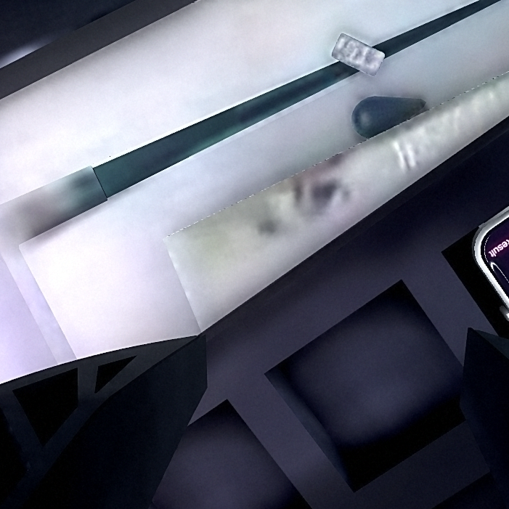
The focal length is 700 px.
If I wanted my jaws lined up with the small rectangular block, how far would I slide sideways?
right by 0.011 m
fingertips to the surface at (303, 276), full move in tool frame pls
left by 0.008 m / down by 0.021 m / forward by 0.103 m
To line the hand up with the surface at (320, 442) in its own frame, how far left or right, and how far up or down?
left by 0.002 m / down by 0.081 m
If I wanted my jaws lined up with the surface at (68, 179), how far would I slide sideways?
left by 0.099 m
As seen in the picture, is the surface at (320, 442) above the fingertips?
no
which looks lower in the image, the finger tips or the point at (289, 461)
the point at (289, 461)
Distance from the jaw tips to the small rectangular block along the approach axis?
around 0.153 m
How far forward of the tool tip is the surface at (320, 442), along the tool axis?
around 0.098 m
